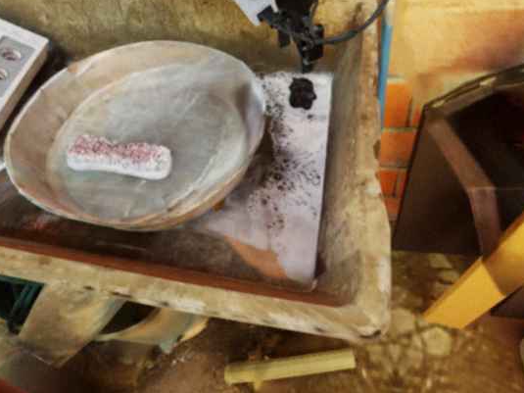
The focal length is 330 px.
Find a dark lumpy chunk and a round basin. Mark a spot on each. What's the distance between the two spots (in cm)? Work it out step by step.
Dark lumpy chunk: pixel (305, 85), depth ≈ 65.1 cm
Round basin: pixel (179, 90), depth ≈ 66.0 cm
Offset across the image ≈ 25.2 cm
Depth offset = 66.0 − 65.1 = 0.9 cm
Distance = √(offset across the image² + depth offset²) = √(25.2² + 0.9²) = 25.2 cm
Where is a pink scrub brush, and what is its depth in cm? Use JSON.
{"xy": [155, 157], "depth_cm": 51.7}
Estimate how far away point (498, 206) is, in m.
0.813
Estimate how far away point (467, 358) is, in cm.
97.0
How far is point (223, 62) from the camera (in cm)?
62.4
